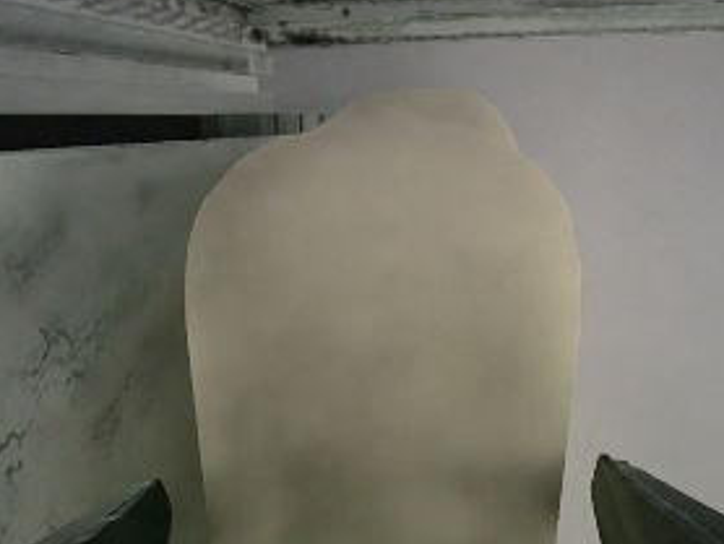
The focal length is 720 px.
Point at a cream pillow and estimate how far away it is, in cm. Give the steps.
Pixel: (433, 480)
Endpoints: (195, 399), (572, 399)
Size in the image = 572 − 195 = 377 px
Real size ≈ 6.7 cm
Distance = focal length × real size / size in the image = 720 × 6.7 / 377 = 12.8 cm
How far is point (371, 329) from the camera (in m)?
0.115
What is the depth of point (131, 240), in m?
0.209
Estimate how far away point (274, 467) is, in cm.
12.7
